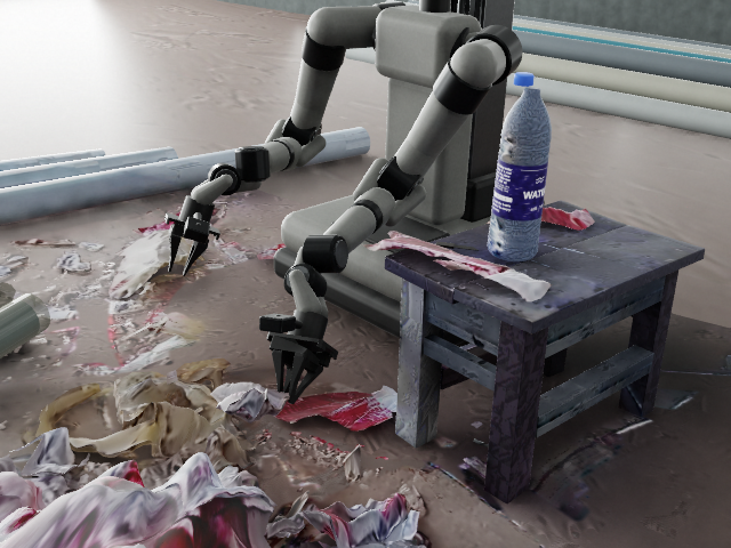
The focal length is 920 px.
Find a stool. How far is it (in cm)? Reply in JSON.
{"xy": [617, 284], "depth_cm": 134.9}
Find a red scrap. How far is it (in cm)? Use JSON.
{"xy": [348, 411], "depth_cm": 158.3}
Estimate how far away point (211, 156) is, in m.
2.623
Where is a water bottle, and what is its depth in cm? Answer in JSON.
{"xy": [525, 190], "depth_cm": 137.4}
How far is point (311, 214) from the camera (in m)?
1.952
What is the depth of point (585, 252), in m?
1.467
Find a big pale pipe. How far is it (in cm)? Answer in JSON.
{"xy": [62, 200], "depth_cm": 235.4}
